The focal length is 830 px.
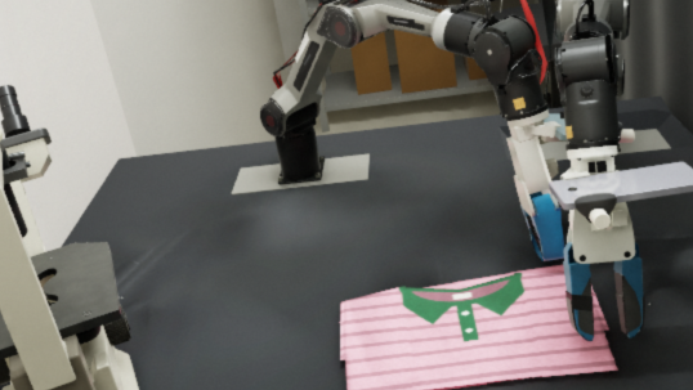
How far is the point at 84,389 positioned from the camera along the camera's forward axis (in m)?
0.850

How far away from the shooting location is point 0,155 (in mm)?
816

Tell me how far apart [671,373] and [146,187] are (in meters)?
1.010

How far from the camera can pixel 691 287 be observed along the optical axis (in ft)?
3.516

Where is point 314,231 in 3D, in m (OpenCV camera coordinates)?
(-0.051, 0.058, 1.341)

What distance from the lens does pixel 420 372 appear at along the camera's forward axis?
0.990 metres

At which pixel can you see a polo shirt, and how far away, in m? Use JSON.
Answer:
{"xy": [379, 340], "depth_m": 1.048}

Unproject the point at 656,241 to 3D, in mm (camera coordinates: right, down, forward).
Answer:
(429, 64, 1173)

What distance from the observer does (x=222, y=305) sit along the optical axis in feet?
3.913

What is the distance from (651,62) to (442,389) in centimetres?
96.5

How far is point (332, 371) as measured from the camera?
3.378 feet

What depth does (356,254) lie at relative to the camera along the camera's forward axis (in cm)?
126.1

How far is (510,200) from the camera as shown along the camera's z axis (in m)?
1.333

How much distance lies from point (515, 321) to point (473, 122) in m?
0.641

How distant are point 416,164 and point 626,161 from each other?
0.351m

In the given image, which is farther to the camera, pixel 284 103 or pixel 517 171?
pixel 284 103

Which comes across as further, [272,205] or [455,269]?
[272,205]

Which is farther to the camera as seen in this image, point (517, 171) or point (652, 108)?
point (652, 108)
